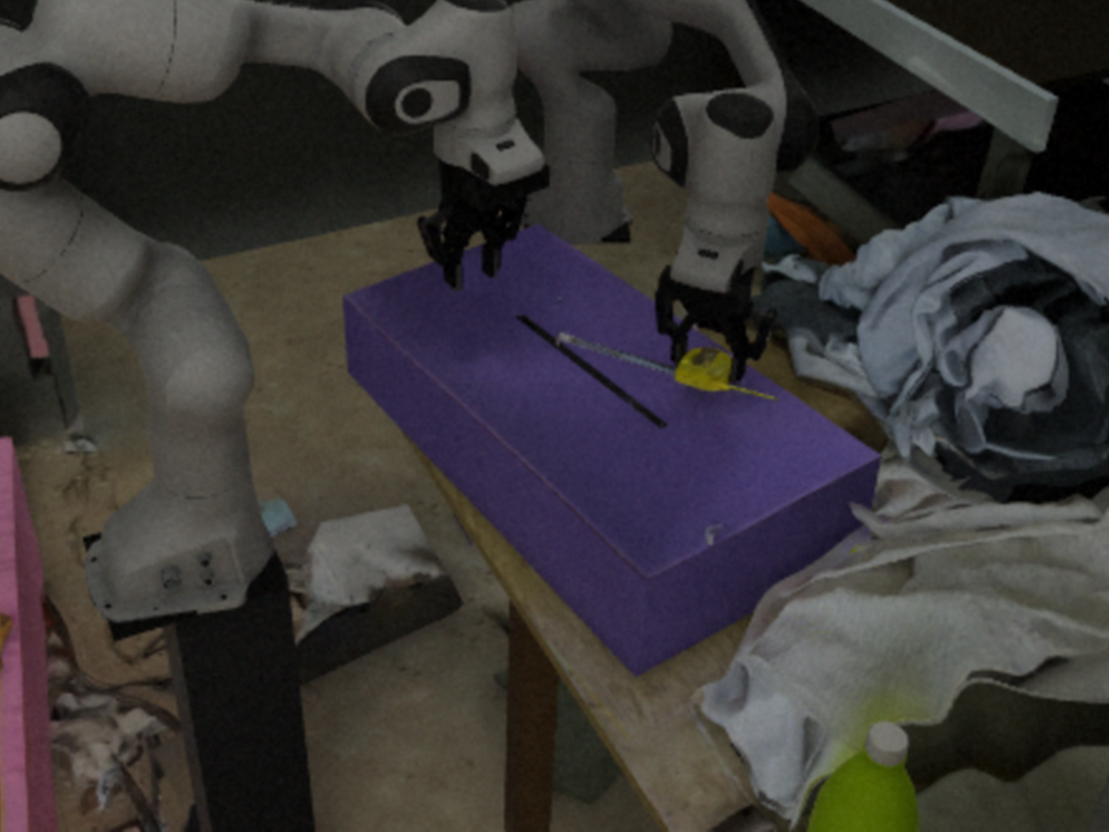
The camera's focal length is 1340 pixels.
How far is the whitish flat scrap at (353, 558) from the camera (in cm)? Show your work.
Actual size ≈ 24.9 cm
Edges: (302, 575), (425, 535)
Size in pixels = √((425 - 302)² + (575 - 535)²) = 129 px
Distance = focal length × actual size / size in pixels = 1340 × 24.9 / 129 = 258.7 cm
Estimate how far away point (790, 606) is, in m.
1.413
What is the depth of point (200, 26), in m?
1.217
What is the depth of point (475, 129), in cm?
139.8
